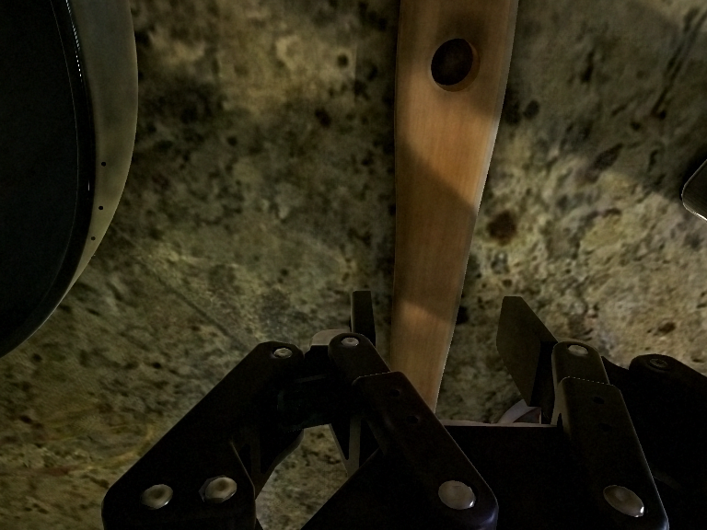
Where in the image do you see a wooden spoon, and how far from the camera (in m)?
(441, 232), 0.148 m

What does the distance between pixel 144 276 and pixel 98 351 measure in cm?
5.0

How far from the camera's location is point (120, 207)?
6.44 inches

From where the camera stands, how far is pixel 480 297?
7.16 inches

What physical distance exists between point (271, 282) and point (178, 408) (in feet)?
0.296

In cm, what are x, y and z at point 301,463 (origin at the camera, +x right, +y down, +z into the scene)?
(-2.7, 10.5, 24.0)

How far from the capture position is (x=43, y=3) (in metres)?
0.122

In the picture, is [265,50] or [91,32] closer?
[91,32]

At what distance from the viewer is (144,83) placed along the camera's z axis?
14.1 cm

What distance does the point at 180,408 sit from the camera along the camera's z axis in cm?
21.9

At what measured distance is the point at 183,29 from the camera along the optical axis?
0.437ft

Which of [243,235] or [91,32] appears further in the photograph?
[243,235]

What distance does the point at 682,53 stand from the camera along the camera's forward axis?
5.29 inches

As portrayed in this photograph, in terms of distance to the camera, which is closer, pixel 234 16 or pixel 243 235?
pixel 234 16

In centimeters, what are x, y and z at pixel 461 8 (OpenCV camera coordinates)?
(2.8, -6.6, 11.8)

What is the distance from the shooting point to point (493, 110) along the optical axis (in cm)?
12.9

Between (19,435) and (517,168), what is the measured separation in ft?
0.877
